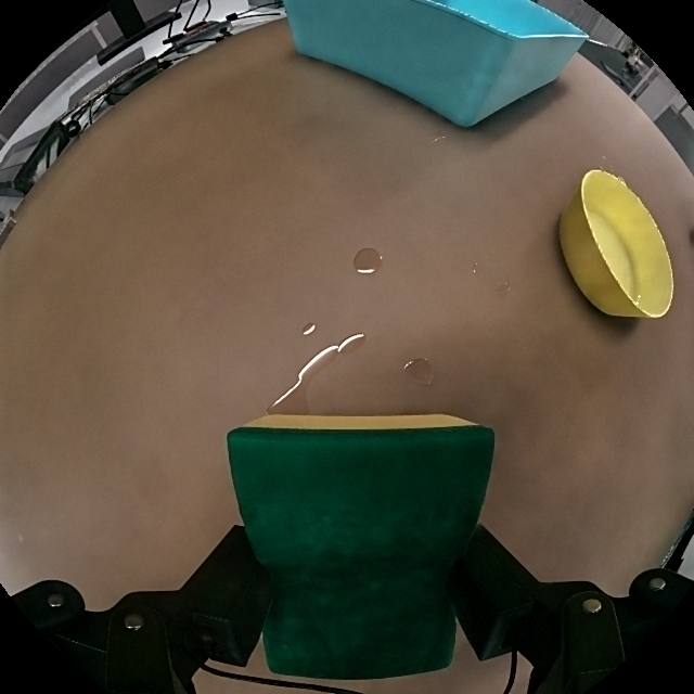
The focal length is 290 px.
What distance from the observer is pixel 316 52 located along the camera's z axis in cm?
19.0

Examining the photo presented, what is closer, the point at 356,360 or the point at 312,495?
the point at 312,495

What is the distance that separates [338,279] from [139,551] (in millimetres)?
246

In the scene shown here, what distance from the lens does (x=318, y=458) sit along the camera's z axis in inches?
2.51

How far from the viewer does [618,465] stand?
14.7 centimetres

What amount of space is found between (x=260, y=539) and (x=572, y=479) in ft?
0.677

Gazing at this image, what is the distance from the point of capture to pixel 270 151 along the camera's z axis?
0.179 metres

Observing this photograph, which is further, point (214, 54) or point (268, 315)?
point (214, 54)

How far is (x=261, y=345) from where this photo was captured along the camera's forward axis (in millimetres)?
159

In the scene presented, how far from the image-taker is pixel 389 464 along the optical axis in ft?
0.209

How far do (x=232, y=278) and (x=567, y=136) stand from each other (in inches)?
14.54

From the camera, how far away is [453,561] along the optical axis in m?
0.063

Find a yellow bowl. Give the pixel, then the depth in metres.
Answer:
[613, 216], 0.161 metres

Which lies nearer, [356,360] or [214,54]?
[356,360]

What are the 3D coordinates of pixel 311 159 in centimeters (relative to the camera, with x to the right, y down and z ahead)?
(-2.5, -13.5, 17.7)

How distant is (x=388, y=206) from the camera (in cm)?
17.2

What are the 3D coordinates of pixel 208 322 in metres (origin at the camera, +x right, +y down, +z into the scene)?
(-0.084, -0.015, 0.161)

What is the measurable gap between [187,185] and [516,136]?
292mm
